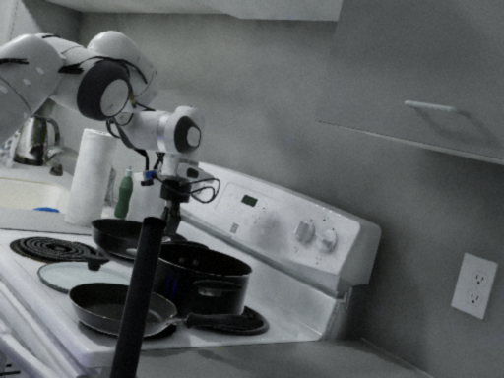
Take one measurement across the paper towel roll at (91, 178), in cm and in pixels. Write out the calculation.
Physical span ≈ 29.5 cm
Edge pixels: (81, 226), (101, 131)
Apparent span = √((101 − 81)² + (226 − 131)²) = 97 px
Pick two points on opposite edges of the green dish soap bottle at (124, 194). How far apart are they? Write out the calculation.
Physical span ≈ 18.2 cm
Edge pixels: (120, 218), (130, 166)
Apparent span = √((130 − 120)² + (218 − 166)²) = 53 px
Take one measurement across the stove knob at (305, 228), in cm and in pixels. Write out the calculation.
Physical span ≈ 5.3 cm
Edge pixels: (299, 241), (309, 221)
Apparent span = √((309 − 299)² + (241 − 221)²) = 22 px
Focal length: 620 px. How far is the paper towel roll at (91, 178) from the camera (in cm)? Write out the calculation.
Distance = focal length × physical span ÷ apparent span = 620 × 29.5 ÷ 97 = 188.6 cm
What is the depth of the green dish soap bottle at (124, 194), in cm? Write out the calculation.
Distance = focal length × physical span ÷ apparent span = 620 × 18.2 ÷ 53 = 212.9 cm
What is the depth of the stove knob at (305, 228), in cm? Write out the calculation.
Distance = focal length × physical span ÷ apparent span = 620 × 5.3 ÷ 22 = 149.4 cm
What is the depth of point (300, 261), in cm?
142.2
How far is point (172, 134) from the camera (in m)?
1.41
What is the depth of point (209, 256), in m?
1.44
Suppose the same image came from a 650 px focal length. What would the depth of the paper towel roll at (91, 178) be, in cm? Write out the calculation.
Distance = focal length × physical span ÷ apparent span = 650 × 29.5 ÷ 97 = 197.7 cm
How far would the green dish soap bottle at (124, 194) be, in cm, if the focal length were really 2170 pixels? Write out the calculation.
Distance = focal length × physical span ÷ apparent span = 2170 × 18.2 ÷ 53 = 745.2 cm
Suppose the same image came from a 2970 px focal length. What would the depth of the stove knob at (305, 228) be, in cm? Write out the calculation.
Distance = focal length × physical span ÷ apparent span = 2970 × 5.3 ÷ 22 = 715.5 cm
